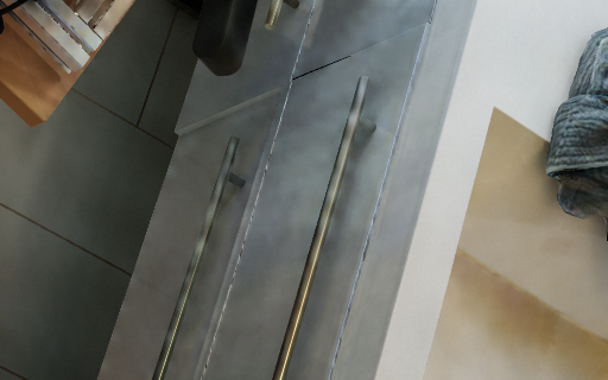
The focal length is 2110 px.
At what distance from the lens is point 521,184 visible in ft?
6.890

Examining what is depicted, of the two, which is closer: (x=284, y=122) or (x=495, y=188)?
(x=495, y=188)

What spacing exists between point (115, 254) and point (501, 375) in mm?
802

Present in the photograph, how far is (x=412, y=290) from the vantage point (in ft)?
6.328

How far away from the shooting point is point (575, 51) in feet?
6.969

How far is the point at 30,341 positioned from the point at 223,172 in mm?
540

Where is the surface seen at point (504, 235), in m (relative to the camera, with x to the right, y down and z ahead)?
(0.203, 0.046, 2.135)

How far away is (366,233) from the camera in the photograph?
201.4cm

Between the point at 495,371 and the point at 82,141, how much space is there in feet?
2.829

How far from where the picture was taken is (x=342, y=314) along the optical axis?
197.8cm

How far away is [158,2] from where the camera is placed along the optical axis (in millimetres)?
2927

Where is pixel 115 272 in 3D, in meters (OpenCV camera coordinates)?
(-0.249, 0.109, 2.790)

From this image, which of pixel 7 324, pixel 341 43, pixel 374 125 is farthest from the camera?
pixel 7 324

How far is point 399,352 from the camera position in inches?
74.96

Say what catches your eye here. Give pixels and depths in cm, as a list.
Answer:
- drawer (304,285): 199.9 cm

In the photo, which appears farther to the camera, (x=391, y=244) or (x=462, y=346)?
(x=462, y=346)

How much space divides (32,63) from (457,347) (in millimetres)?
522

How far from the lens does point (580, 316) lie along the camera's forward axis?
2212 millimetres
